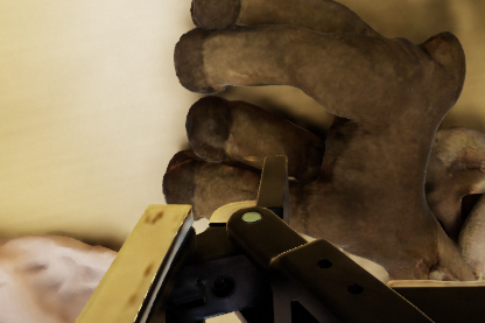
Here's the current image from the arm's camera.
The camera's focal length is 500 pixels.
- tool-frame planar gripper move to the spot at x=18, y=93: 6.7 in to the left, then 0.3 in up
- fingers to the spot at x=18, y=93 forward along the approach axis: 2.9 in
